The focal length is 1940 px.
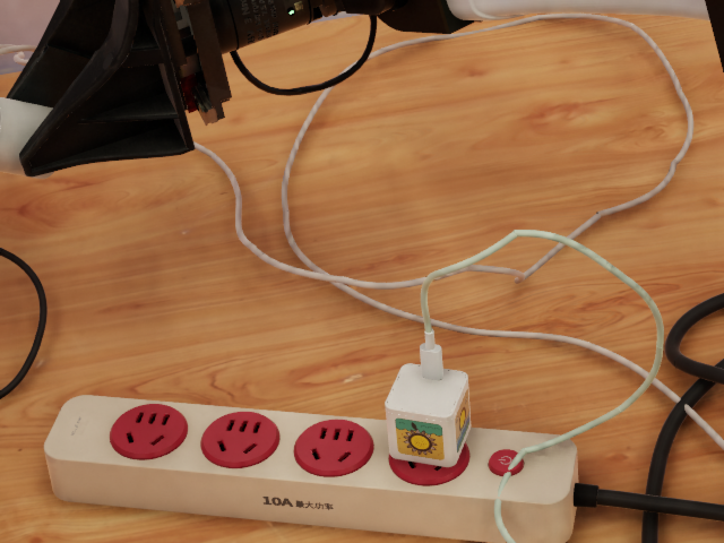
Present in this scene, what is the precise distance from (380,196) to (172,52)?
0.853 feet

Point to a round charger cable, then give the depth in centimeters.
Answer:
(259,253), 101.2 centimeters

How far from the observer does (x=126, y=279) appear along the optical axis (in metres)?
1.060

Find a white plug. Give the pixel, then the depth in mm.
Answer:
[441,422], 859 mm

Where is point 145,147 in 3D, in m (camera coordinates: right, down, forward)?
(-0.102, -0.058, 0.913)

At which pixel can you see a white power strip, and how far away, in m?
(283, 481), 0.885 m

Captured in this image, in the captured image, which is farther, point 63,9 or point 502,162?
point 502,162

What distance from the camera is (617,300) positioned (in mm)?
1012

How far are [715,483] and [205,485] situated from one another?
23.7cm

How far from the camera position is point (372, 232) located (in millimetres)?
1076

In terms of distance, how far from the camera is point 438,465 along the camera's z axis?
0.877 metres

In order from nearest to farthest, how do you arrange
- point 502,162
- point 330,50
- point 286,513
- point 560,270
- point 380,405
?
point 286,513
point 380,405
point 560,270
point 502,162
point 330,50

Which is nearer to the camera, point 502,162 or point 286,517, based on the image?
point 286,517

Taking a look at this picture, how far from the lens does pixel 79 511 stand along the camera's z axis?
3.019ft

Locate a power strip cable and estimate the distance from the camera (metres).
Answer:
[713,377], 0.929 metres

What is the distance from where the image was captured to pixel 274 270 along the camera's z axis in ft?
3.463

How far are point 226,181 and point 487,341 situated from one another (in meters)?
0.213

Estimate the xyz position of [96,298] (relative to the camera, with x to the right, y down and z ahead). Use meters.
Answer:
(-0.144, 0.014, 1.049)

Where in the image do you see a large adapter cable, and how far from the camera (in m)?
(10, 387), 0.988 m

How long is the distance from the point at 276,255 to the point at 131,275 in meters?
0.080

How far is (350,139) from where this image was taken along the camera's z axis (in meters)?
1.150

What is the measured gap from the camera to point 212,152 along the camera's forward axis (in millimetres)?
1145
